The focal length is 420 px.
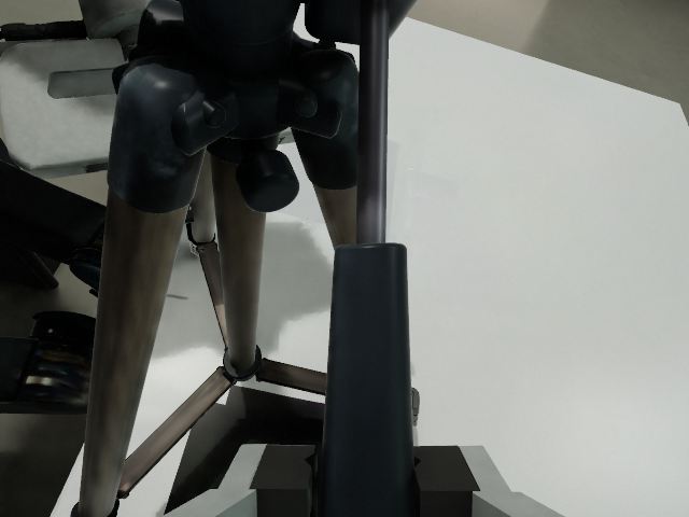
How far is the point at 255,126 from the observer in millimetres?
103

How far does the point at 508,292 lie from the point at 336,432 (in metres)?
0.489

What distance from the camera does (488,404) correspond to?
1.443ft

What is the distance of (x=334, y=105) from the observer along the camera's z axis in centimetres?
10.0

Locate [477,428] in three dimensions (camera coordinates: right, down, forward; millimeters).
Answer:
(133, 170, 425)

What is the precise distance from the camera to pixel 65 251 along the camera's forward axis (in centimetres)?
67.9

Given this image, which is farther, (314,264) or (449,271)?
(449,271)

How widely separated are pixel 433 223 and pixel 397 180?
7.8cm

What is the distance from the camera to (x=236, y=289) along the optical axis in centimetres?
19.7

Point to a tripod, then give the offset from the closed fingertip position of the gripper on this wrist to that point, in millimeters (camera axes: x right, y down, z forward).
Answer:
(216, 155), offset (-40, -74, 34)

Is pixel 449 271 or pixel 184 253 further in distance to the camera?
pixel 449 271

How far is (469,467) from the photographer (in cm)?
7.3

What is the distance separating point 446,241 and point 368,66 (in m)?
0.474

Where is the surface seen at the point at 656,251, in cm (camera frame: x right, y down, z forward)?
(44.8, -1.0, 60.9)

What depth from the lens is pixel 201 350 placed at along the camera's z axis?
15.97 inches

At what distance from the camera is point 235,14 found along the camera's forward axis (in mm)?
82

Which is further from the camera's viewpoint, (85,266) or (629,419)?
(85,266)

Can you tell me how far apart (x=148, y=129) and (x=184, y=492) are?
0.349 m
